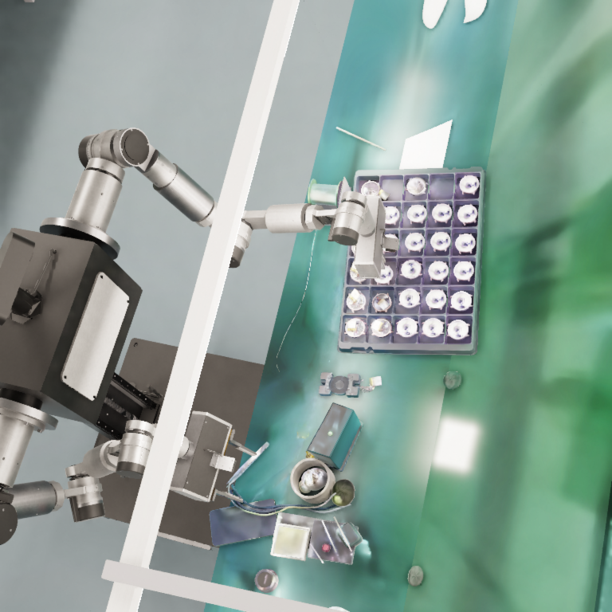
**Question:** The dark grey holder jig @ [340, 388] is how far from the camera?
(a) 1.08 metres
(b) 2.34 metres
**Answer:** (b)

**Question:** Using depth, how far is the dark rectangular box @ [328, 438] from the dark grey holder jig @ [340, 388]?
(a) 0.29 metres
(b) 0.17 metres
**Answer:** (b)

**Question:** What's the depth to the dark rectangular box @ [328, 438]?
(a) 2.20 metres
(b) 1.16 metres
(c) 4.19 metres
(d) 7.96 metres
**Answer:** (a)

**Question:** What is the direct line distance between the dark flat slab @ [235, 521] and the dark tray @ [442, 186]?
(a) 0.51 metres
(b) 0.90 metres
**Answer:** (b)

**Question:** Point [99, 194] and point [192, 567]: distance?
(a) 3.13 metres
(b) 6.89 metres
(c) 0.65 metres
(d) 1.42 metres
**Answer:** (d)

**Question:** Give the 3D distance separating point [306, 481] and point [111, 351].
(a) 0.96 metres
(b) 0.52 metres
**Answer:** (b)

